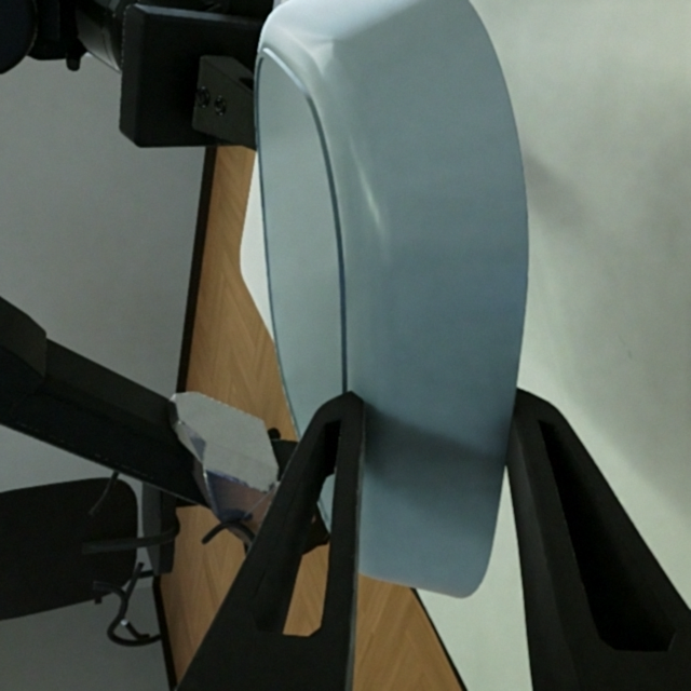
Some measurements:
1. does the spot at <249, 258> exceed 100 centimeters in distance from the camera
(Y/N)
N
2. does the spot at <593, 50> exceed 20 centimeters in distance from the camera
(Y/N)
Y
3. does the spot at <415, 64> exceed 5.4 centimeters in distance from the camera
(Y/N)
Y
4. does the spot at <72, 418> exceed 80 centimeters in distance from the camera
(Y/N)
N
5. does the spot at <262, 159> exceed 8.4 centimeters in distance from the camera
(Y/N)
Y
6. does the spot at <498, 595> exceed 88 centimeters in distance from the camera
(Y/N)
N
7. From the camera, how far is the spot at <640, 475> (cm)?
28 centimeters
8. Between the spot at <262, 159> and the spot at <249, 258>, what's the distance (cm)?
57 centimeters
